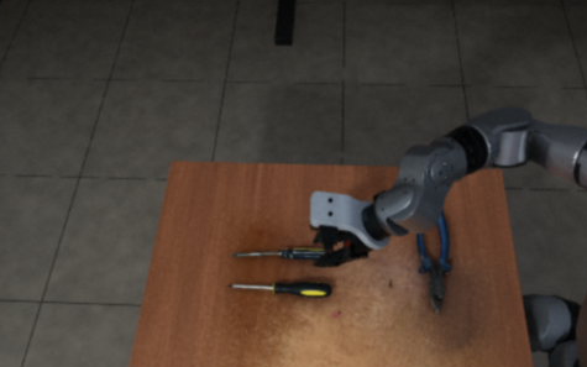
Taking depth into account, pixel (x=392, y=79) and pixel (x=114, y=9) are 1.24 metres apart.
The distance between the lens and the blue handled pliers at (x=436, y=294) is 0.80 metres.
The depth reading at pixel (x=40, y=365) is 1.52 metres.
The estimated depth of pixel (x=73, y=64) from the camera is 2.18 metres.
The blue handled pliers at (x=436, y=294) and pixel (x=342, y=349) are 0.17 metres apart.
